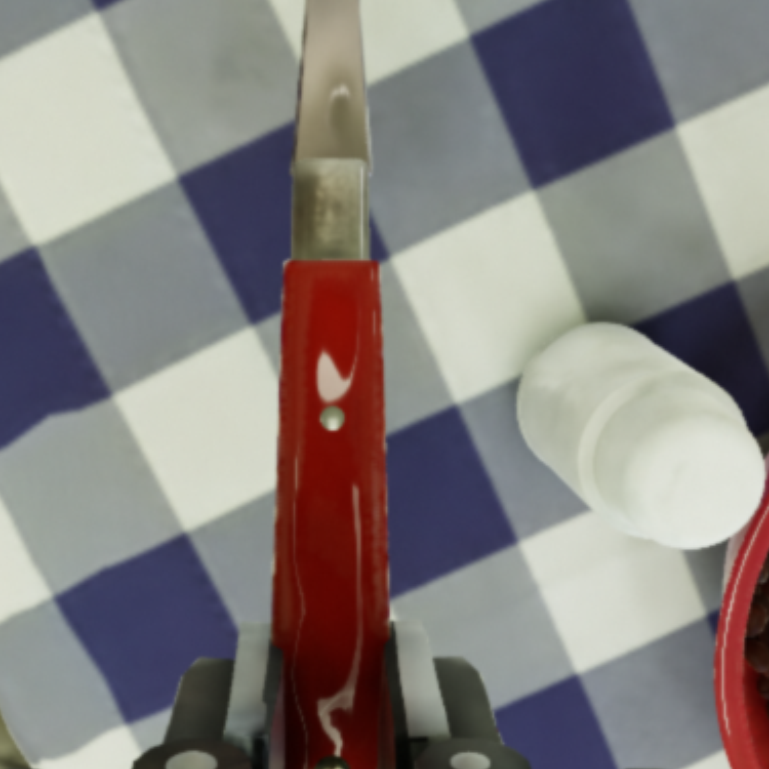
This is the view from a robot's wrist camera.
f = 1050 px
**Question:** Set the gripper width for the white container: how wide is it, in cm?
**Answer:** About 3.8 cm.

